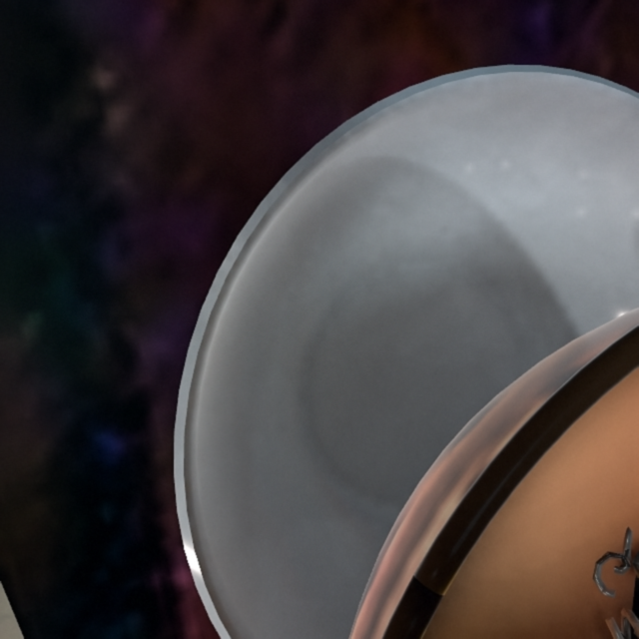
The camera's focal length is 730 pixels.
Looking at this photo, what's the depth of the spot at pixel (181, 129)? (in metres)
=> About 0.175 m.
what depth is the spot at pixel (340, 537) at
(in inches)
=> About 7.1 in.
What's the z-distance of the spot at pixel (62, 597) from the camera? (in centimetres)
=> About 17.7 cm.
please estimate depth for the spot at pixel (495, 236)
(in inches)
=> About 7.3 in.
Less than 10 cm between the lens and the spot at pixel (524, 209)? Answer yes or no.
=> No.
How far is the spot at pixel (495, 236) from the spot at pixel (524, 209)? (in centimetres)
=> About 1.0 cm.
